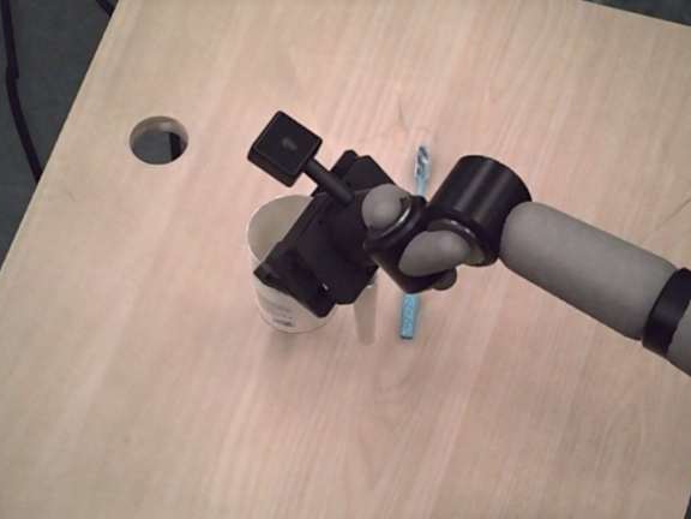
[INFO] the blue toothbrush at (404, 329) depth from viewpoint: 2.5 meters
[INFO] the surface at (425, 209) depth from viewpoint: 2.1 meters
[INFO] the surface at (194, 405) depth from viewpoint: 2.4 meters
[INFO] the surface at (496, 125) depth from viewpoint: 2.6 meters
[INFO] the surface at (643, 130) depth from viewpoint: 2.6 meters
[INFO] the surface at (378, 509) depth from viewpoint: 2.4 meters
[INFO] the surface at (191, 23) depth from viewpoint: 2.6 meters
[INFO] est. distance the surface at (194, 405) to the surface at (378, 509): 0.2 meters
